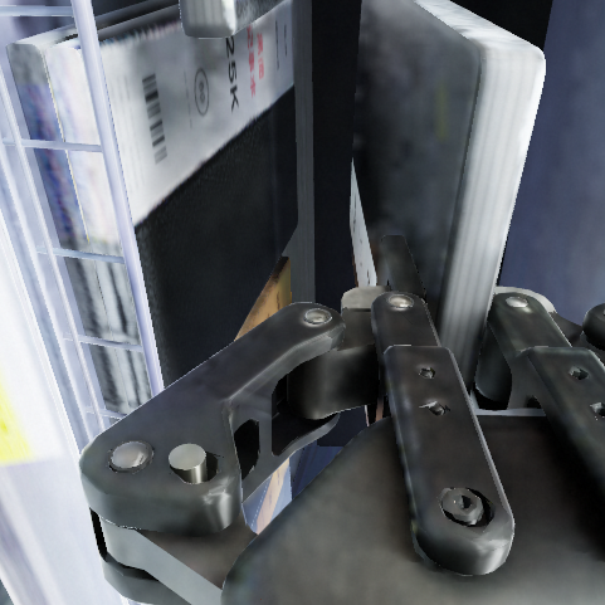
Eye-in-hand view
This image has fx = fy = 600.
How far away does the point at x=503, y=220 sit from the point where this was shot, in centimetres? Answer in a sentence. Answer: It's roughly 11.3 cm from the lens.
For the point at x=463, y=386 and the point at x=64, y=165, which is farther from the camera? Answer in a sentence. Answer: That's the point at x=64, y=165.
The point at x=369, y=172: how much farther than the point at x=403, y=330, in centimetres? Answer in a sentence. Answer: Depth difference is 12.6 cm.
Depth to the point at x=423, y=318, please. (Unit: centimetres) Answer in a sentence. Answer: It's about 11.8 cm away.
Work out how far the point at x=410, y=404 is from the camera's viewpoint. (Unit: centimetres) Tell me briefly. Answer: Close to 8.9 cm.
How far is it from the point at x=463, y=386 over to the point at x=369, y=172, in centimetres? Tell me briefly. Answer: Just about 16.1 cm.
